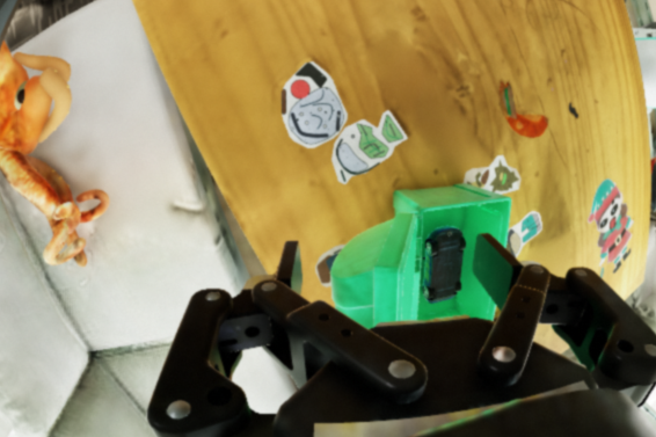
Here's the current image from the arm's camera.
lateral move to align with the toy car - right: 70 millimetres
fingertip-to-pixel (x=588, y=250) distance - 342 millimetres
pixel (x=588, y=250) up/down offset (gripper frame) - down: 90 millimetres
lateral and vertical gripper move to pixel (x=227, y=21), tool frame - left: 102 millimetres; up: 130 millimetres
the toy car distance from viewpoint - 274 millimetres
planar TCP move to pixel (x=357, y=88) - left: 8 millimetres; up: 78 millimetres
